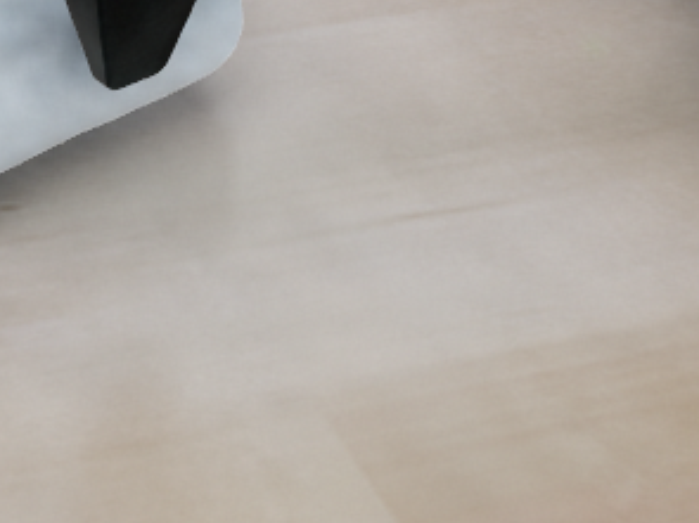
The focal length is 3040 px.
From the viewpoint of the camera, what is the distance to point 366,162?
44.9cm

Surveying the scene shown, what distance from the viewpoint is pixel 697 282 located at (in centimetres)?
42.6

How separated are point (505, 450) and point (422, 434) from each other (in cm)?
1.1

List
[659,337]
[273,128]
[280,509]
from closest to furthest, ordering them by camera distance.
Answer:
[280,509], [659,337], [273,128]

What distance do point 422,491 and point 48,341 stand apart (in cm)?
5.7

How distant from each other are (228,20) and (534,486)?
4.07 inches

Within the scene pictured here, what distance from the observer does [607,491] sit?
0.383 metres

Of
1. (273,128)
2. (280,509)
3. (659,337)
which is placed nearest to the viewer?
(280,509)

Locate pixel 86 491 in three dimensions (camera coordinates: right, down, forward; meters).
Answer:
(-0.033, 0.029, 0.377)

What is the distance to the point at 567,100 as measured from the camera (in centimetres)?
46.9

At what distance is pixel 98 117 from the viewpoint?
0.442 m

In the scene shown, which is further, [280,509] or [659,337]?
[659,337]

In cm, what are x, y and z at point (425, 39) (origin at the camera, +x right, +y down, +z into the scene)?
(1.2, -3.5, 48.3)

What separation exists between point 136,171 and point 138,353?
0.047m

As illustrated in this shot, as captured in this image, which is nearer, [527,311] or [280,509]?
[280,509]

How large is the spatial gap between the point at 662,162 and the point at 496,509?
9.3cm

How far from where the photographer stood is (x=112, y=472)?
38.1cm

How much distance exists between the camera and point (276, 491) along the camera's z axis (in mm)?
379

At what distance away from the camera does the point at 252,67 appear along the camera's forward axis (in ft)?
1.548

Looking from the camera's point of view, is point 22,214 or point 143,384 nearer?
point 143,384

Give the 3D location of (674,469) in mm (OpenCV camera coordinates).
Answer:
(41, 27, 388)

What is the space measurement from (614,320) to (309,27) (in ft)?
0.302

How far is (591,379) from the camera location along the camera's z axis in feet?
1.326
